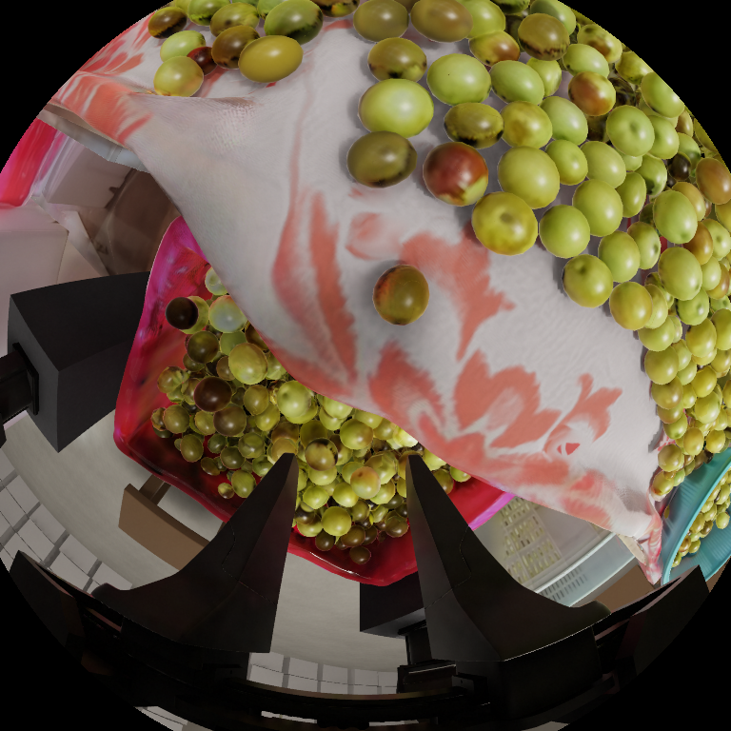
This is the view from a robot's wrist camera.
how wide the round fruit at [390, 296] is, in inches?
Around 1.0 inches
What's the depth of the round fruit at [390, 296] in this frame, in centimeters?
Around 11.8 centimeters
